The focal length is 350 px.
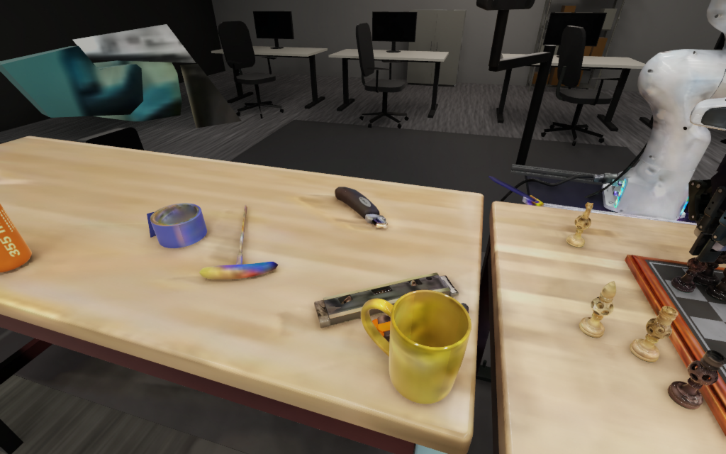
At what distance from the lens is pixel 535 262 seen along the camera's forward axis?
24.59 inches

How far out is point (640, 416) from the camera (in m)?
0.39

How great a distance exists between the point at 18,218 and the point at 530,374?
1016mm

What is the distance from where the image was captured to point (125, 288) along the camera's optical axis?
57.1cm

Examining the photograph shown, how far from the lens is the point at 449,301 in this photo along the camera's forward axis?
40.9cm

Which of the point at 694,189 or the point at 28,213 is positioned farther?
the point at 28,213

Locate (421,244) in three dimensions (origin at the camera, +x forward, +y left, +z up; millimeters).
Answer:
(672, -111, -33)

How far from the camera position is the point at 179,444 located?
1.31 metres

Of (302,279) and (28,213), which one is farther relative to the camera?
(28,213)

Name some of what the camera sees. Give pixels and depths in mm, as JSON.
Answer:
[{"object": "blue tape roll", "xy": [183, 231], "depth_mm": 649}, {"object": "yellow mug", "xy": [415, 316], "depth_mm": 437}]

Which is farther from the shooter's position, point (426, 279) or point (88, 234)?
point (88, 234)

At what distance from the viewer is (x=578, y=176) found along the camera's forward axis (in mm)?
1023

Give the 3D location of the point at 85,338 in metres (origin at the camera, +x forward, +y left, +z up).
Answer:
(0.524, 0.412, -0.166)

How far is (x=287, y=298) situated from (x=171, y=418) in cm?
123.1

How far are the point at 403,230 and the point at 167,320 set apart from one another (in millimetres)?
434

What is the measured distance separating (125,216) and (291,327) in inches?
20.30

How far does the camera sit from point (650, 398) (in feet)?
1.35

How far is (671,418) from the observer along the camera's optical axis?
0.39 meters
